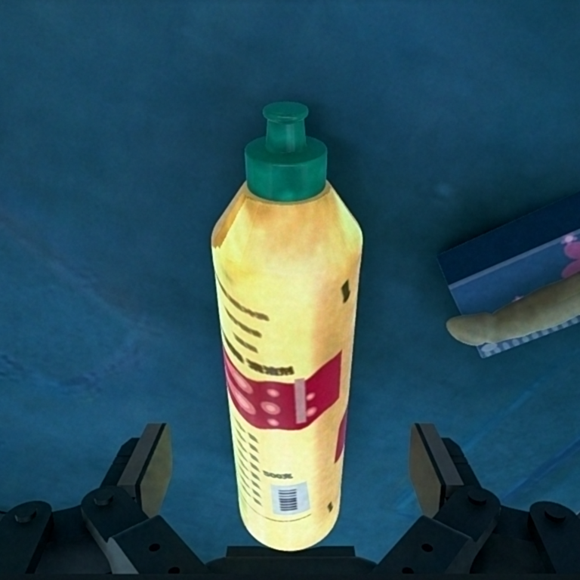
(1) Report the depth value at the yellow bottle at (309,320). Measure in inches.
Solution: 7.7 inches
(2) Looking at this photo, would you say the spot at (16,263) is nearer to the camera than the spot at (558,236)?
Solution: no
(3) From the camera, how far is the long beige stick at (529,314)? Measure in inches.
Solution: 8.7 inches
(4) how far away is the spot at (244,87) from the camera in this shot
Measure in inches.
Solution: 8.0 inches
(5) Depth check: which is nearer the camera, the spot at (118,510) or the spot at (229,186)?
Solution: the spot at (118,510)
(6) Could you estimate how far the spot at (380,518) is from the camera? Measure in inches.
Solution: 14.8 inches
